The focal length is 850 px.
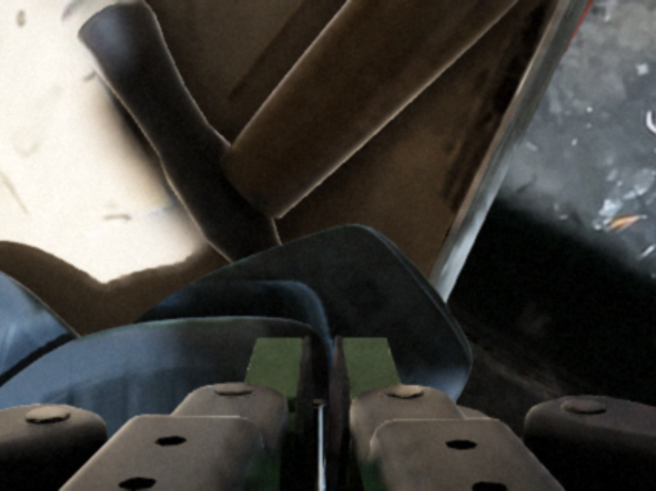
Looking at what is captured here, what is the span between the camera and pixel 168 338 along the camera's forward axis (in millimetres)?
225

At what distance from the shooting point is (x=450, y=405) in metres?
0.09

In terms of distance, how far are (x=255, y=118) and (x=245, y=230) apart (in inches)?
1.28

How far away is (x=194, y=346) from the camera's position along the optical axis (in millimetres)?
219

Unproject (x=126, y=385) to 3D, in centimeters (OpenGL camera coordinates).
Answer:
(-5.3, -3.7, -22.6)

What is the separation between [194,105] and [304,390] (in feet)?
0.56

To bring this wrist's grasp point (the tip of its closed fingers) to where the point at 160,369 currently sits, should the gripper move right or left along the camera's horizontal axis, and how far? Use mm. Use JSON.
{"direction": "left", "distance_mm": 43}

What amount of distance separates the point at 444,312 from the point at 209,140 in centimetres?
9.4

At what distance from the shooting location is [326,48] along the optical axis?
0.23 metres

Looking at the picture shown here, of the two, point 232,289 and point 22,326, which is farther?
point 22,326

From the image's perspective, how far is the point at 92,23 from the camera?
0.25 m

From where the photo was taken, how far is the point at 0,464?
0.258 feet

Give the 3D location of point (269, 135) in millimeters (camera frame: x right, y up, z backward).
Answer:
(-16, 30, -236)

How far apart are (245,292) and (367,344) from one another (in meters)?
0.10

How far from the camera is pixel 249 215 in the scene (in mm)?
248

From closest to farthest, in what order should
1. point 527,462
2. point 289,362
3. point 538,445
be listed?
point 527,462, point 538,445, point 289,362

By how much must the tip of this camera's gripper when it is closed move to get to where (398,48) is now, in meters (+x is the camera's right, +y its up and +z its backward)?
(0.020, 0.078, -0.082)

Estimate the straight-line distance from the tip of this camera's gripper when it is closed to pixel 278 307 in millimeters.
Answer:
84

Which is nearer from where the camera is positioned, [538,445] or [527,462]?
[527,462]

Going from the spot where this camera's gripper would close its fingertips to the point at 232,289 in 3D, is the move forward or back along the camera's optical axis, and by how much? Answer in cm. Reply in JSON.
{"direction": "forward", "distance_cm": 9.0}

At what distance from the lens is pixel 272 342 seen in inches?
5.27

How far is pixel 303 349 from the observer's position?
0.420 ft

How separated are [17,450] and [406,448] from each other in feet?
0.13

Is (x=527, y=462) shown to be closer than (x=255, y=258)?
Yes

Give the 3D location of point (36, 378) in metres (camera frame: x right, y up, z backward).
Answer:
(-0.082, -0.037, -0.238)

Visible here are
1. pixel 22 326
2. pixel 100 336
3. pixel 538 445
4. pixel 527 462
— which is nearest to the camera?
pixel 527 462
